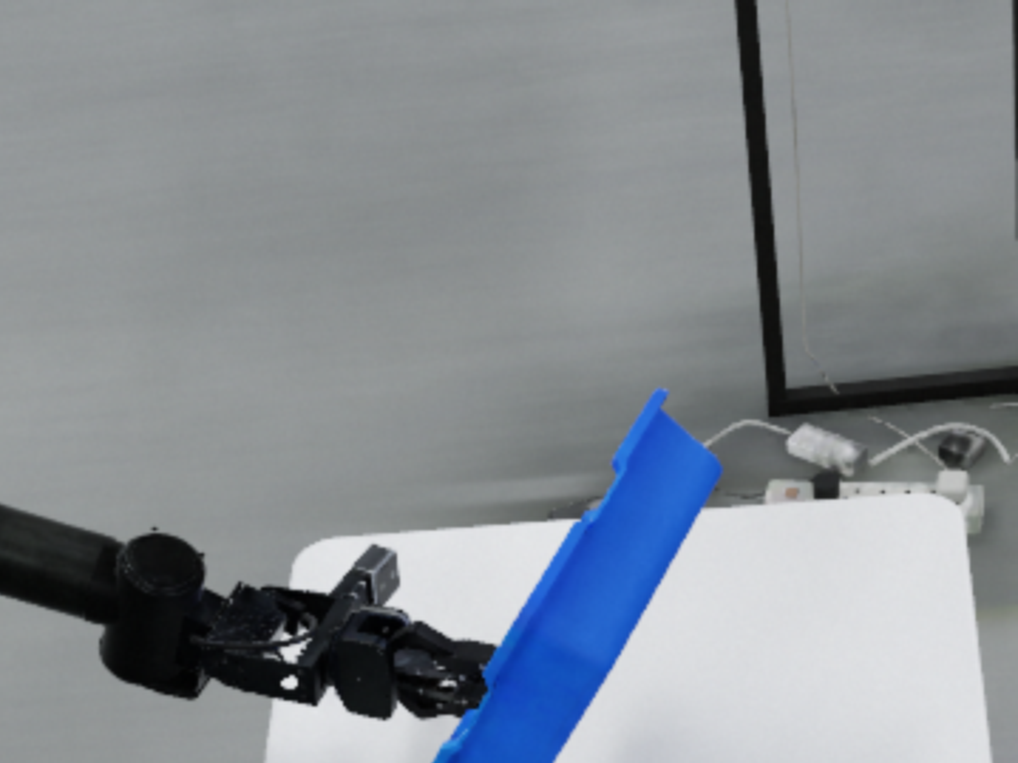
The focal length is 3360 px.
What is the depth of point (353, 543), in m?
3.110
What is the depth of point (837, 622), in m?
2.905
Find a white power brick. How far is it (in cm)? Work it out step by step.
Position in the image: (837, 449)
Edge pixels: (791, 436), (864, 463)
Size in the image = √((864 - 791)² + (463 - 436)²) = 78 px
Real size ≈ 10.0 cm
Distance from the camera = focal length · real size / size in the image = 3360 · 10.0 / 78 = 430.8 cm
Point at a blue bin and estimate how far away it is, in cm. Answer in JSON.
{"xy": [554, 696], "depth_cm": 250.6}
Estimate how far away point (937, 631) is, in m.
2.874
